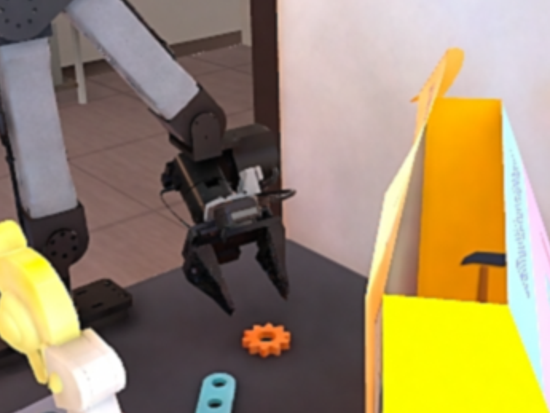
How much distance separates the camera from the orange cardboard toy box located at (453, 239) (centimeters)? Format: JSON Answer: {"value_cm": 86.2}
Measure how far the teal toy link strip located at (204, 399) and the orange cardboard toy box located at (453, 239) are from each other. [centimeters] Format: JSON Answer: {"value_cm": 29.9}
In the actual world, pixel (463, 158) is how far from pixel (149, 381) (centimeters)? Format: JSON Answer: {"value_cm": 40.4}
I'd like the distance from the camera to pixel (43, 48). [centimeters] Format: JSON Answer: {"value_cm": 86.5}
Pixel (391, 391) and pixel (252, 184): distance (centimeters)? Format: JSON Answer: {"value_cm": 46.1}
